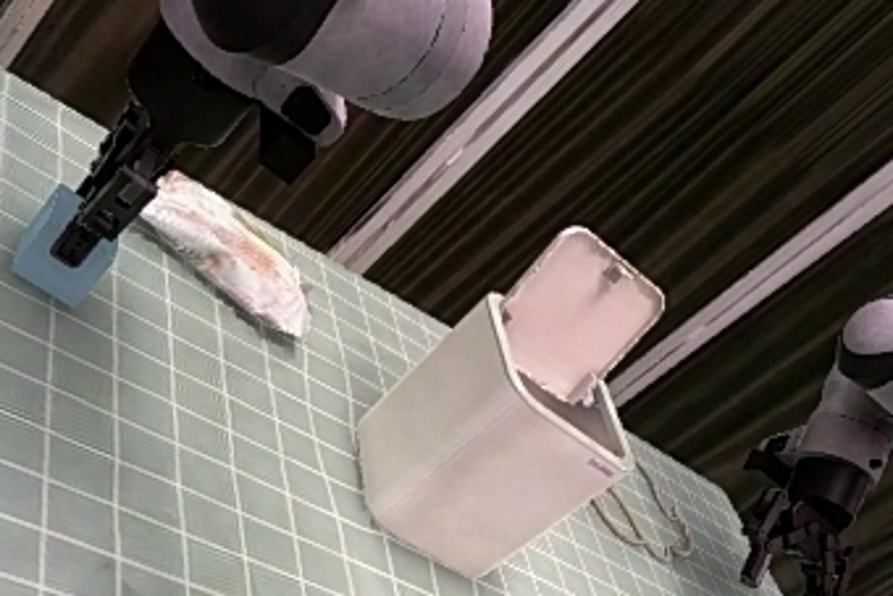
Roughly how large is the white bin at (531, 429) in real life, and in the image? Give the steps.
Real size ~ 29.0 cm
Opposite edges: (402, 540), (656, 286)
Size in the image = sqrt((656 - 402)**2 + (540 - 286)**2) = 359 px
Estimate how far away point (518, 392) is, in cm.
79.8
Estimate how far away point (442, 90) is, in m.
0.60
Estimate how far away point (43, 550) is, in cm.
62.2
